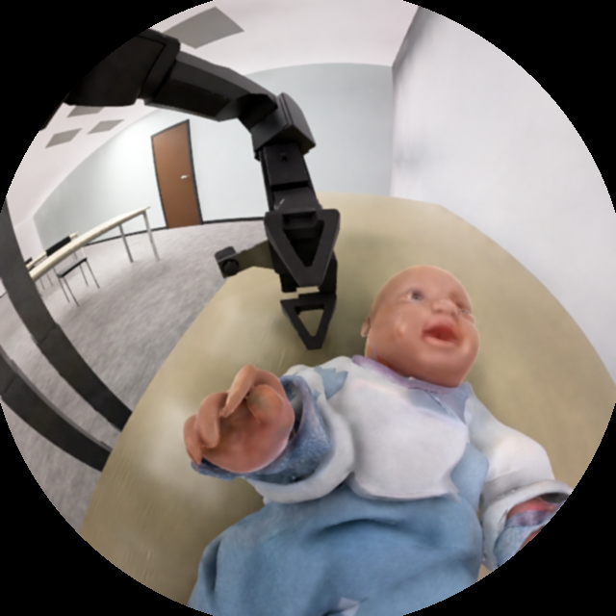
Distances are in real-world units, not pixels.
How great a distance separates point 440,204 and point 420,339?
1479 millimetres

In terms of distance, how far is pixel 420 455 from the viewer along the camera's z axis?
82 mm

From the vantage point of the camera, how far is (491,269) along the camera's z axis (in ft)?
1.413

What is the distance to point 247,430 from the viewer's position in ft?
0.201

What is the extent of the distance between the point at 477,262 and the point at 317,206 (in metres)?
0.486

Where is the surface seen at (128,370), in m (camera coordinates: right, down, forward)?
(-1.169, 0.404, 1.075)

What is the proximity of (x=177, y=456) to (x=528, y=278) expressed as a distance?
81.5 cm

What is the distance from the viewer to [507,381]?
0.188 m

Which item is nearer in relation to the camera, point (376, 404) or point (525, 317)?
point (376, 404)

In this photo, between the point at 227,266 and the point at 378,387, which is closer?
the point at 378,387

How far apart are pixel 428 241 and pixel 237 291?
0.535 m

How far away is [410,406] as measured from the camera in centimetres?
10.9

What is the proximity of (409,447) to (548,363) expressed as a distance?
0.339m

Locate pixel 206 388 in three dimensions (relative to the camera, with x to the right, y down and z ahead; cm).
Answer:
(-10.9, 8.6, 21.1)

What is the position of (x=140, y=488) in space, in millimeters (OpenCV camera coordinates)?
(-153, 164, 111)

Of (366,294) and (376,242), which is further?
(376,242)

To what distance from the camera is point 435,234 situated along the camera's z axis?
0.617 metres

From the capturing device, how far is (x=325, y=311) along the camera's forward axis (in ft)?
0.807

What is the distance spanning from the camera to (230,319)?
0.304 m

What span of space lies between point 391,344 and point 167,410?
22.5cm

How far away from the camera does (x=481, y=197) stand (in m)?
0.690

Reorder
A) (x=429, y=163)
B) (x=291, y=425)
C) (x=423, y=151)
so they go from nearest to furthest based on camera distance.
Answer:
(x=291, y=425), (x=429, y=163), (x=423, y=151)

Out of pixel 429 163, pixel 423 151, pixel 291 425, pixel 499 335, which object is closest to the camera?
pixel 291 425
